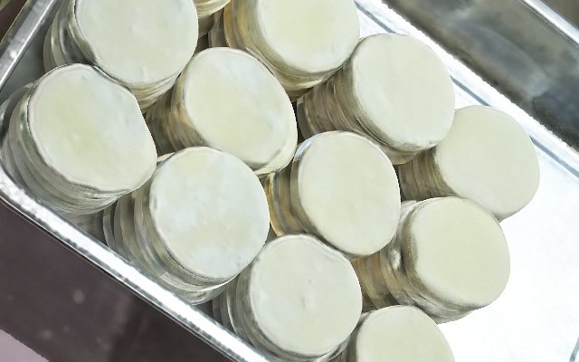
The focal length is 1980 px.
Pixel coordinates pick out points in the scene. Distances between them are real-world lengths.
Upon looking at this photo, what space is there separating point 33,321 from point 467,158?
11.03 inches

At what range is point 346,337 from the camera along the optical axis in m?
1.102

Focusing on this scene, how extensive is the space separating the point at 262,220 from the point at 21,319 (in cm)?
14.3

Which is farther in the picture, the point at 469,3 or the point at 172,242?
the point at 469,3

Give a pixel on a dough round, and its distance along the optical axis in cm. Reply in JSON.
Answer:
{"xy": [439, 232], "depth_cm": 114.2}

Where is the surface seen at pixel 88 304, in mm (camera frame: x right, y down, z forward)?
(-111, 68, 1096)

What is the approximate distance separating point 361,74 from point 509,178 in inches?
4.59

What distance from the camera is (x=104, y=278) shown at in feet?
3.629

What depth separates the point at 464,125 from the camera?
118.7 cm

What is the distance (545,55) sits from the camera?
49.83 inches

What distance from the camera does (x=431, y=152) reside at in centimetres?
117.4

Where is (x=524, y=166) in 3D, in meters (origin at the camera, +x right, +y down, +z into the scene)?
(0.142, -0.008, 1.199)

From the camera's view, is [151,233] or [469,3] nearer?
[151,233]

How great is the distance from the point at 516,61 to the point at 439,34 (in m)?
0.053

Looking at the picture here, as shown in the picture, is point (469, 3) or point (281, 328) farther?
point (469, 3)

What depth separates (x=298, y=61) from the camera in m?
1.135

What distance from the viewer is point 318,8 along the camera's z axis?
1155 millimetres

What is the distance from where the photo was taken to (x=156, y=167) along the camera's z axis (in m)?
1.075
